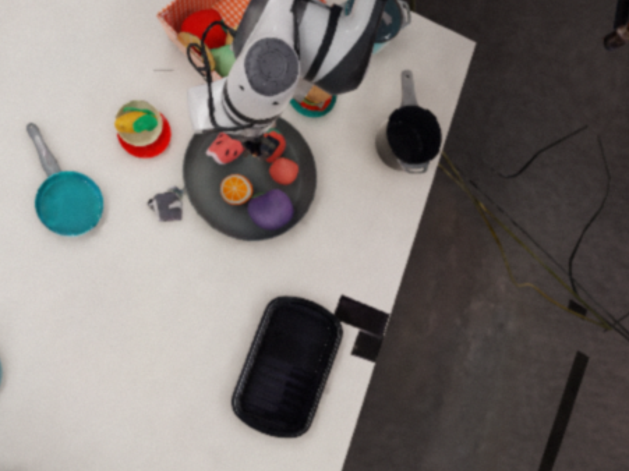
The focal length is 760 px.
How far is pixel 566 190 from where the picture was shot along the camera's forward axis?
2.495 metres

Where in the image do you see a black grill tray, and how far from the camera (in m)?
(261, 397), 1.368 m

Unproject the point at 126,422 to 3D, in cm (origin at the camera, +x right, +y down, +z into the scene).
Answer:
(-32.7, 32.7, 130.3)

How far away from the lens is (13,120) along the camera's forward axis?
1.337 meters

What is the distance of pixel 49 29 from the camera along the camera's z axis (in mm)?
1379

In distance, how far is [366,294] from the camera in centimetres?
145.5

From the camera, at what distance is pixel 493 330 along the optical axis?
234.4 cm

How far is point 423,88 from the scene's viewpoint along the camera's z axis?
1556mm

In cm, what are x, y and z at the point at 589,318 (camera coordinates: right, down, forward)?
(89.3, 27.1, 243.9)

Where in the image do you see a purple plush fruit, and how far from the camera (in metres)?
(269, 215), 1.361 metres

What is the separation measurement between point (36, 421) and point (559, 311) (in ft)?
5.593

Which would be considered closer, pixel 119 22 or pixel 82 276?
pixel 82 276

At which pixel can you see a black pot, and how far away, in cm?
(413,126), 153.1 cm

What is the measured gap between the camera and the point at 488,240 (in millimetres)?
2391

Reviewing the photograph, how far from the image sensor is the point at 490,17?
2.525 meters

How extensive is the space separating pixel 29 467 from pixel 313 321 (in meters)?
0.550

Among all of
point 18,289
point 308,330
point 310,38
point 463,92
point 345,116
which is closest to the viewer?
point 310,38

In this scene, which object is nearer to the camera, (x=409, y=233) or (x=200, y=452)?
(x=200, y=452)

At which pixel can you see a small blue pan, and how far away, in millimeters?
(76, 192), 1342 millimeters

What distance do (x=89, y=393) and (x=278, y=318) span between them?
35.7 cm

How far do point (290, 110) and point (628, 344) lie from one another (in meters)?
1.579

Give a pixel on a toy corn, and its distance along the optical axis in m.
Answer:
[124, 124], 1.326 m
